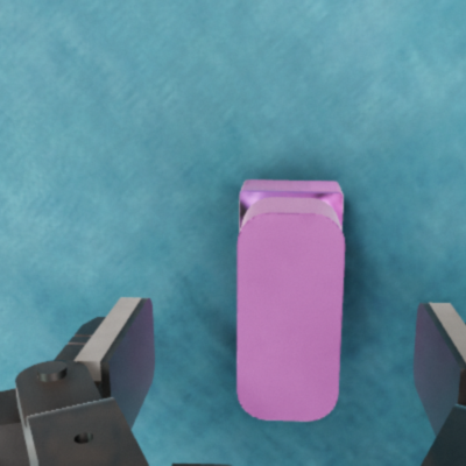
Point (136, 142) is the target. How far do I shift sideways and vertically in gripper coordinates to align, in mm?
46 mm to the left, 41 mm up
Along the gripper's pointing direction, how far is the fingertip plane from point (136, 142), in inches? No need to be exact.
2 in
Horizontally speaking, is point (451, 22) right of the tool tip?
yes
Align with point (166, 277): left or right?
left
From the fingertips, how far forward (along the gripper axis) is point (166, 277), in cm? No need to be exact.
5 cm
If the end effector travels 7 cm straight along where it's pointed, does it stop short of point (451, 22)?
no
